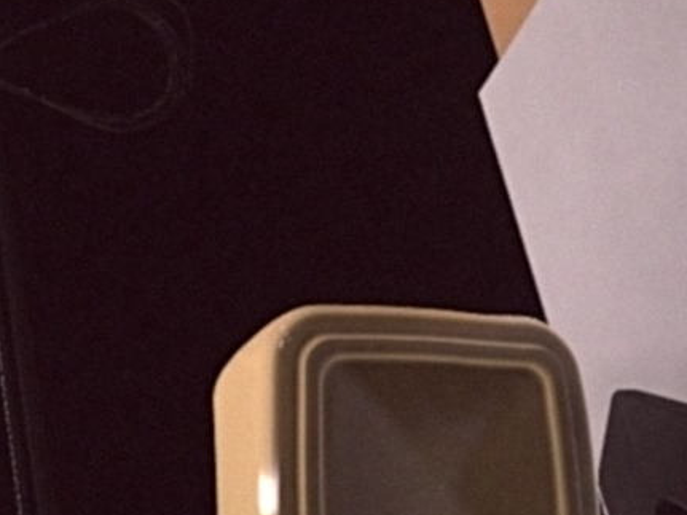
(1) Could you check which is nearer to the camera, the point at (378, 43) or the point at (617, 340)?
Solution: The point at (617, 340).
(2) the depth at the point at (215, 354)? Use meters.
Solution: Approximately 1.38 m.
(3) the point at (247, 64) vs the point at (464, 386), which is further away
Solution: The point at (247, 64).
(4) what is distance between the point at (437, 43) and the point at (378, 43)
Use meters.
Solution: Approximately 0.13 m.
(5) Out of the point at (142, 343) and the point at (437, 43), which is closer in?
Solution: The point at (142, 343).
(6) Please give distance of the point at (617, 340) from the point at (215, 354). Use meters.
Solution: Approximately 0.95 m.
